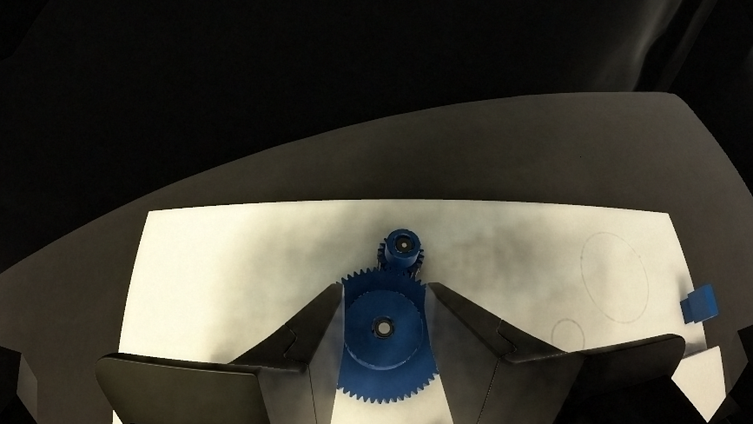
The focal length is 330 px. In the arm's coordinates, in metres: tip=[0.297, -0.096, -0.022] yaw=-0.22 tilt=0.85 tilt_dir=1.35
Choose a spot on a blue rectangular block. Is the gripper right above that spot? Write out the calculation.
Blue rectangular block: pixel (699, 304)
Spot straight below the gripper: (380, 316)
Error right in the picture: about 0.214 m
Error up in the picture: about -0.007 m (measured in the arm's xy plane; from this camera angle, the point appears above the landing spot)
Picture right, in the arm's axes = (cos(yaw), sin(yaw)) = (cos(-0.22), sin(-0.22)) = (0.976, -0.218)
Picture up, in the arm's axes = (-sin(yaw), cos(yaw)) = (0.218, 0.976)
Move = error right * picture right + error up * picture up = 0.214 * (0.976, -0.218) + (-0.007) * (0.218, 0.976) = (0.207, -0.053) m
Goal = tip + move = (0.297, -0.096) + (0.207, -0.053) = (0.504, -0.149) m
Distance to move = sqrt(0.207^2 + (-0.053)^2) = 0.214 m
Lined up (within 0.02 m)? 0.214 >= 0.02, so no
